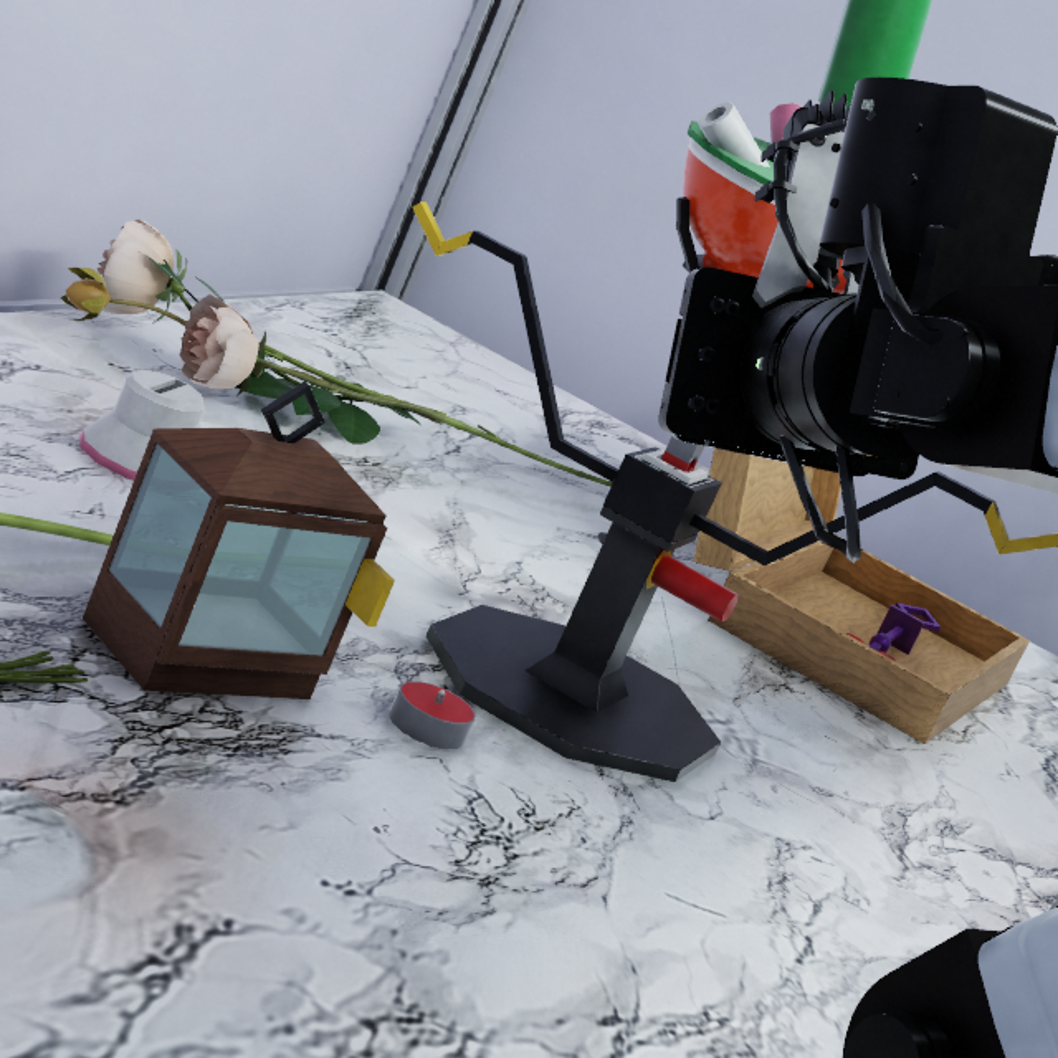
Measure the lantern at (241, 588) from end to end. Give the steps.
True span ≈ 13.8 cm
Edges: (202, 693), (314, 398)
Span in pixels = √((314 − 202)² + (693 − 398)²) = 316 px
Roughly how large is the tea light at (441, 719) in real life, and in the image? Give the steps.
True span ≈ 3.8 cm
Edges: (393, 700), (470, 731)
Span in pixels = √((470 − 393)² + (731 − 700)²) = 83 px
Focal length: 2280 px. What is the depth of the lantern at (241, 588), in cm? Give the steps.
Depth = focal length × true span / span in pixels = 2280 × 13.8 / 316 = 99.6 cm
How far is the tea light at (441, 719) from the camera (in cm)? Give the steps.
Depth = focal length × true span / span in pixels = 2280 × 3.8 / 83 = 104.4 cm
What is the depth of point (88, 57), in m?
1.400
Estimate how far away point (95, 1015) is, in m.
0.746
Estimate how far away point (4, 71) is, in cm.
133.6
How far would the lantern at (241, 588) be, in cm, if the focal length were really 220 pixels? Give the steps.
Depth = focal length × true span / span in pixels = 220 × 13.8 / 316 = 9.6 cm
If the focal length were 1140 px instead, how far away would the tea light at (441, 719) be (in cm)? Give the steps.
Depth = focal length × true span / span in pixels = 1140 × 3.8 / 83 = 52.2 cm
